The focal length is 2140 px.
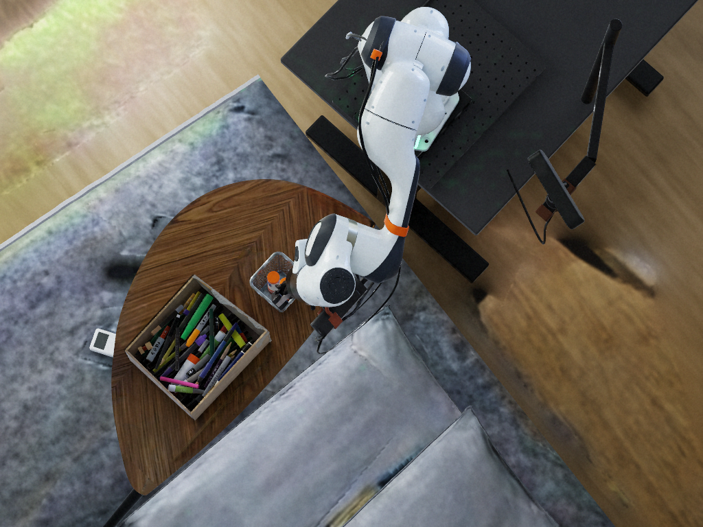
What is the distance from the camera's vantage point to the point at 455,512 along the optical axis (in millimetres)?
4806

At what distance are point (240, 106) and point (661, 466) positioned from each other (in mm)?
1441

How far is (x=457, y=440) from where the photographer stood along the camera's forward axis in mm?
4820

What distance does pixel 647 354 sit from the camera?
5617mm

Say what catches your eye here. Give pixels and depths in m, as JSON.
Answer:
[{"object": "pen", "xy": [191, 310], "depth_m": 4.520}]

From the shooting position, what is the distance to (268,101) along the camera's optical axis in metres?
5.251

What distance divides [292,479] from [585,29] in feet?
4.053

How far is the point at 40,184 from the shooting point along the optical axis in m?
5.700

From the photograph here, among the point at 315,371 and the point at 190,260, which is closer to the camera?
the point at 190,260

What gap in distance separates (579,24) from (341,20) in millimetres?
550

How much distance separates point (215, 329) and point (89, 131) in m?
1.378

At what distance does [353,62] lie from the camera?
4.924 m

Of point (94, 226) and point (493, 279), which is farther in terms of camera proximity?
point (493, 279)

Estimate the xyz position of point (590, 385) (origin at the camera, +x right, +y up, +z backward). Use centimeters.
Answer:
(62.3, -31.8, -559.6)

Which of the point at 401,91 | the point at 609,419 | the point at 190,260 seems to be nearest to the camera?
the point at 401,91

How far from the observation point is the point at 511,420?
5068 millimetres

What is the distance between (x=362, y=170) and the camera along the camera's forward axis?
222.61 inches

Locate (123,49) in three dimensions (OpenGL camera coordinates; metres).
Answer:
(-0.616, 0.577, -5.790)
